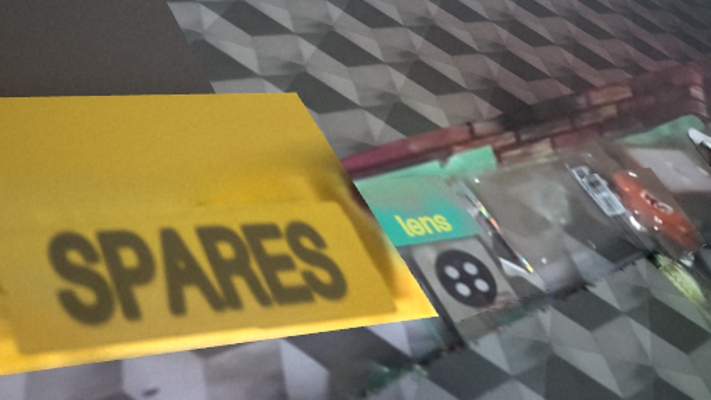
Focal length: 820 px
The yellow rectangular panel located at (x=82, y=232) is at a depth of 17.7cm.
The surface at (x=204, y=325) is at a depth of 17.3cm.
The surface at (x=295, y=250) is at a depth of 20.0cm.
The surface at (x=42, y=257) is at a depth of 16.9cm.
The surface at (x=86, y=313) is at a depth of 16.4cm.
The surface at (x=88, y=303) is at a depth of 16.6cm.
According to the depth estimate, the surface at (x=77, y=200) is 18.3cm from the camera.
